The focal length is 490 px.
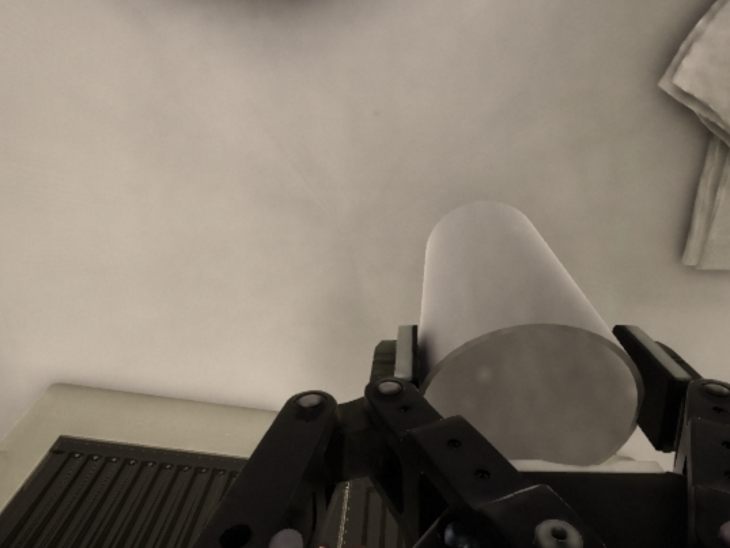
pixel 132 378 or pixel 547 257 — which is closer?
pixel 547 257

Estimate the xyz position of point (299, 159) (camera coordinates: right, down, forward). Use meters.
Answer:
(-0.037, -0.066, 0.286)

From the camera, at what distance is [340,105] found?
269mm

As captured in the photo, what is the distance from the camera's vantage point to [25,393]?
1.298 ft

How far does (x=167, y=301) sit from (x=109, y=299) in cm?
4.0

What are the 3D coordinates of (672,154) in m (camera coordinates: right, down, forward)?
(0.174, -0.067, 0.265)

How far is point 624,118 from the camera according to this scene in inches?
10.17

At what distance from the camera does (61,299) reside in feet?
1.144

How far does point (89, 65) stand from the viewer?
0.889 ft

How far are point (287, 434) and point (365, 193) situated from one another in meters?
0.207

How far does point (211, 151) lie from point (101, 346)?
0.577ft

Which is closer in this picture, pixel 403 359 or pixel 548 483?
pixel 548 483

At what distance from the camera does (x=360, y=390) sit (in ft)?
1.213

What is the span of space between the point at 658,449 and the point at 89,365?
0.376 meters

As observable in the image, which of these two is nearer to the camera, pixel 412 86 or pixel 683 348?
pixel 412 86

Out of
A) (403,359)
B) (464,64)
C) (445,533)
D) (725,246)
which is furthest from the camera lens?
(725,246)

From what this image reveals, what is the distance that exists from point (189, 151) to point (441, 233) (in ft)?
0.542

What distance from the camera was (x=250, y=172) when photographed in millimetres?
292

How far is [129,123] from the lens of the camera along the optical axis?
0.284m

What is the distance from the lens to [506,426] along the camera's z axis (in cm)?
17.3

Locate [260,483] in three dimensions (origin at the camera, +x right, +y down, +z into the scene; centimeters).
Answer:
(-1.9, 3.8, 9.0)

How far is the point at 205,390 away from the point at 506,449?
27.4cm

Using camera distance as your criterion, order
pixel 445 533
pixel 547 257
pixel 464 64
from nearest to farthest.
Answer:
pixel 445 533, pixel 547 257, pixel 464 64
